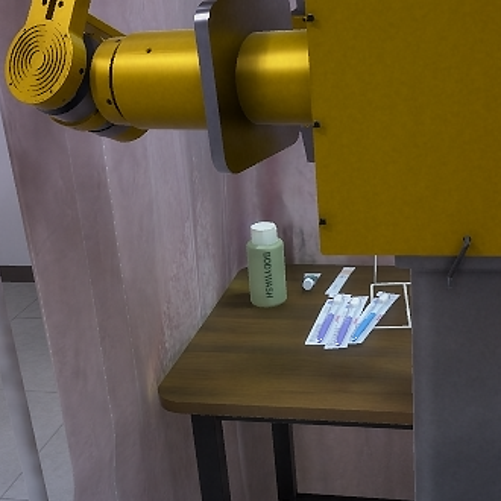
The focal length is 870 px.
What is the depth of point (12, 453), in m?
2.663
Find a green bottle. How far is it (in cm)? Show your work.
Location: (264, 258)
Opposite edges: (264, 246), (268, 306)
Size in pixels = sqrt((268 - 264)^2 + (306 - 246)^2) = 60 px
Real size ≈ 12.1 cm
Distance = focal length * real size / size in pixels = 870 * 12.1 / 60 = 175.4 cm
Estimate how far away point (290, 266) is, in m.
1.880
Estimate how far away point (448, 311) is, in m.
0.839
